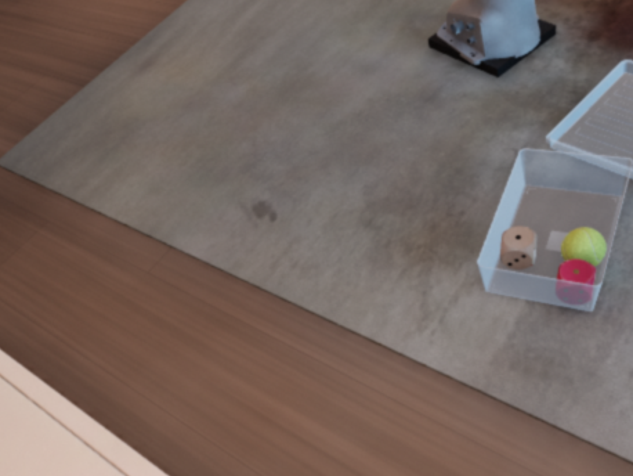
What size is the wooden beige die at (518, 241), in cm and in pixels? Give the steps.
Actual span: about 6.8 cm
Edge pixels: (518, 225), (518, 269)
Span in the image = 269 - 225 = 44 px
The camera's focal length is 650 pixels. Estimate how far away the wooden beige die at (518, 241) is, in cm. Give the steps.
Distance = focal length * actual span / span in the image = 650 * 6.8 / 44 = 100.5 cm
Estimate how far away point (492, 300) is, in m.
0.989
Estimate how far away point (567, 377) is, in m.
0.885
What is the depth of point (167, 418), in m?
1.017
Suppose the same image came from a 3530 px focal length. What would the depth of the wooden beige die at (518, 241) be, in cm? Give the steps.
Distance = focal length * actual span / span in the image = 3530 * 6.8 / 44 = 545.5 cm
